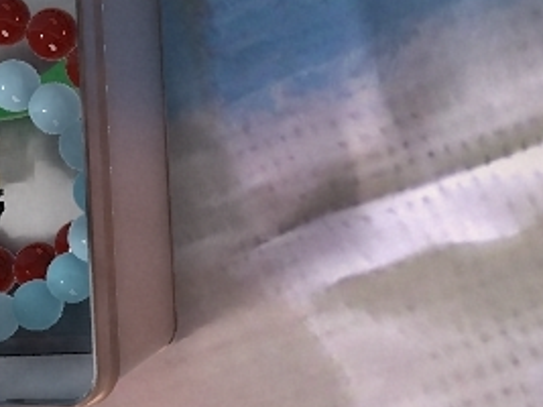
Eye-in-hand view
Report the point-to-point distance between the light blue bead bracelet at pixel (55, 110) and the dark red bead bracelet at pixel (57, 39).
Estimated: 0.7 inches.
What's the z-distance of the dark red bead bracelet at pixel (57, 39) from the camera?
Close to 7.7 inches.
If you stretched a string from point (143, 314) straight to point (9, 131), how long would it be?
Somewhere around 2.7 inches.
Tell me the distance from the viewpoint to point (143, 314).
That's 7.1 inches.
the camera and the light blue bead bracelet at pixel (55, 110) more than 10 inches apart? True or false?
False.
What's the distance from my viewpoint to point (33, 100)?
That's 7.5 inches.
